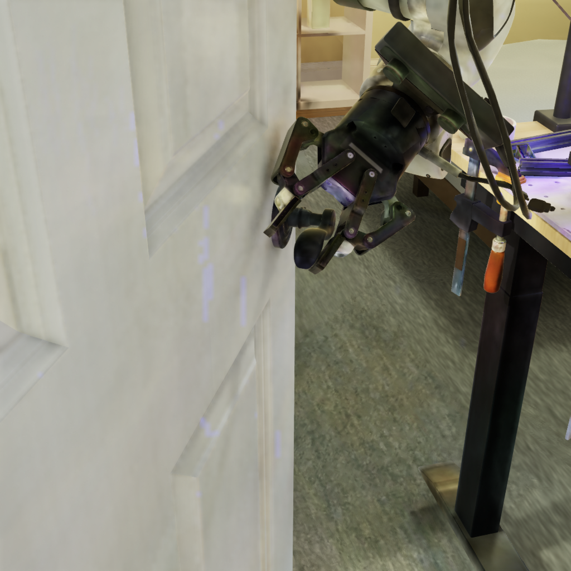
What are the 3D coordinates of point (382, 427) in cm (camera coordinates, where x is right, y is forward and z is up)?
(23.4, 184.9, -34.1)

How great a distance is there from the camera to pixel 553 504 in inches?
64.34

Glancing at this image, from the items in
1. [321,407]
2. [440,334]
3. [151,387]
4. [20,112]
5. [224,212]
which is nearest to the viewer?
[20,112]

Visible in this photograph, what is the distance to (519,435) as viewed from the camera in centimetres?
182.2

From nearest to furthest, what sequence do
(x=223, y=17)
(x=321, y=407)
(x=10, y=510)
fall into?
1. (x=10, y=510)
2. (x=223, y=17)
3. (x=321, y=407)

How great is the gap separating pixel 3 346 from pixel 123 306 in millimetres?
98

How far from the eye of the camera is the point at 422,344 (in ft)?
7.06

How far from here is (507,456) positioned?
4.380 feet

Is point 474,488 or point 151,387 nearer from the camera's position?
point 151,387

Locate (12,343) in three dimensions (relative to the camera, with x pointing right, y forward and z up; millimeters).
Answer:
(-125, 352, -27)

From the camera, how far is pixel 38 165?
334mm

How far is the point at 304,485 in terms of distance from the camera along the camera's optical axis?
1.68 metres

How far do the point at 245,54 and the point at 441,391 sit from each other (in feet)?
4.96

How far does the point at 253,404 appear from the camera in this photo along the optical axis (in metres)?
0.75

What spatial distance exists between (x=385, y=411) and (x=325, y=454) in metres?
0.22

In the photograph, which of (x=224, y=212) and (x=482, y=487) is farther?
(x=482, y=487)

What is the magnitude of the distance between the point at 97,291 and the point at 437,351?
1.81 m

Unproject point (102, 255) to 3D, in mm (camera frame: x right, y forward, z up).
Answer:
(-96, 403, 16)

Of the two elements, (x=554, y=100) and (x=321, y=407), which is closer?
(x=321, y=407)

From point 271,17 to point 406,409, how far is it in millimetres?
1409

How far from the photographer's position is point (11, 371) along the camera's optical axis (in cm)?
34.6

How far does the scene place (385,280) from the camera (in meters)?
2.47

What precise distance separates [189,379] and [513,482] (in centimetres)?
131.8
